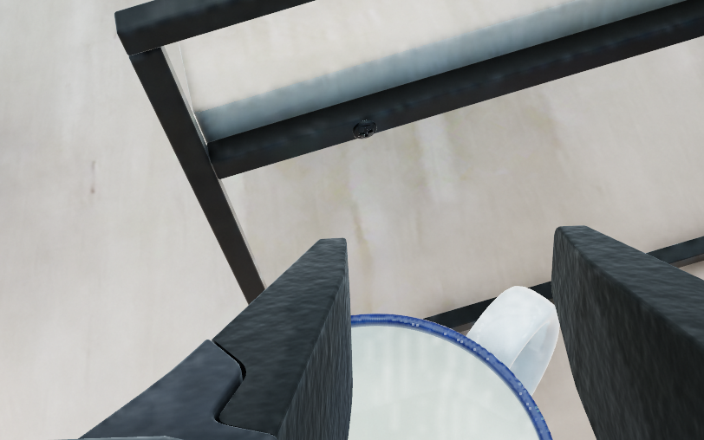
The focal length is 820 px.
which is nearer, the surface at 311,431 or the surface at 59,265 The surface at 311,431
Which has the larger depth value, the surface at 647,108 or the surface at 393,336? The surface at 647,108
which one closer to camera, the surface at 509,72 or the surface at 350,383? The surface at 350,383
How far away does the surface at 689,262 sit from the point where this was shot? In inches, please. 12.8 in
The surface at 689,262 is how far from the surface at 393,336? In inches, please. 6.4 in
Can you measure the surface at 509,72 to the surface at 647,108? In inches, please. 7.3 in
